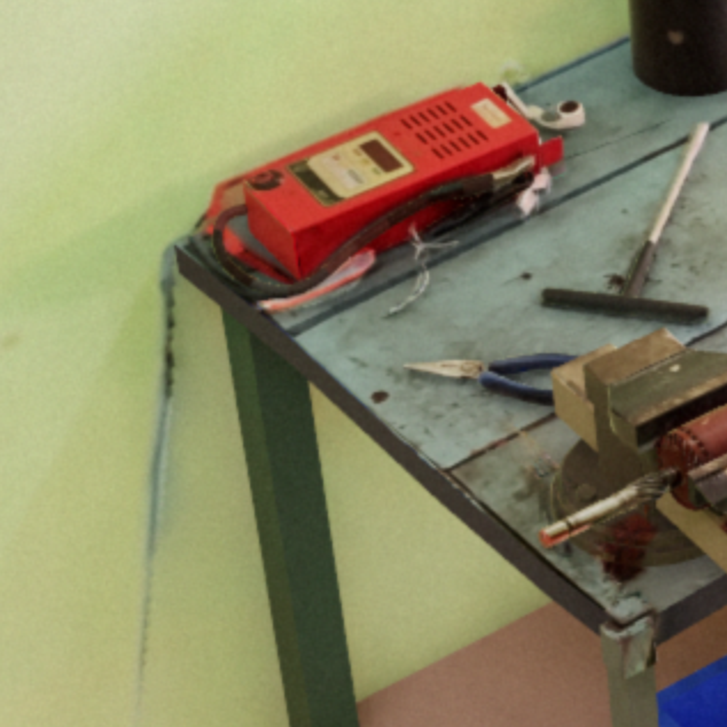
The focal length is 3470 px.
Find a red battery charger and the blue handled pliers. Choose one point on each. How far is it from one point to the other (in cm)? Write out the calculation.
Red battery charger: pixel (482, 134), depth ≈ 318.5 cm
Blue handled pliers: pixel (498, 374), depth ≈ 299.2 cm
Offset across the image ≈ 21.6 cm
Depth offset = 318.5 − 299.2 = 19.3 cm
Total distance = √(offset across the image² + depth offset²) = √(21.6² + 19.3²) = 29.0 cm
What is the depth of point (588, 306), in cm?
305.5
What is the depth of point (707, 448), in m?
2.655
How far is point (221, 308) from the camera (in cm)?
322.9
